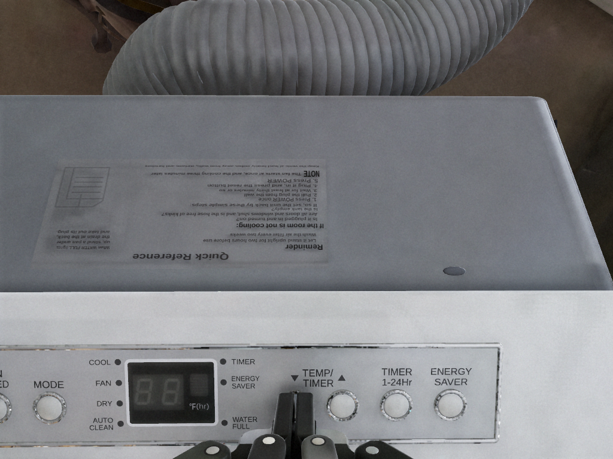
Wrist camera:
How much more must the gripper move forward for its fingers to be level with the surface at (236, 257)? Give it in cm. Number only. 3.3
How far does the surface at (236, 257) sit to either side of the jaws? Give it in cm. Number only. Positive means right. -3.1
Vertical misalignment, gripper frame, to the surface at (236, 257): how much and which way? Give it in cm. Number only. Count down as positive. -6.7
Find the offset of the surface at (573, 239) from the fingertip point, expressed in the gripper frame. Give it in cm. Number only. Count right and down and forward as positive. +14.6, -7.5, +4.0
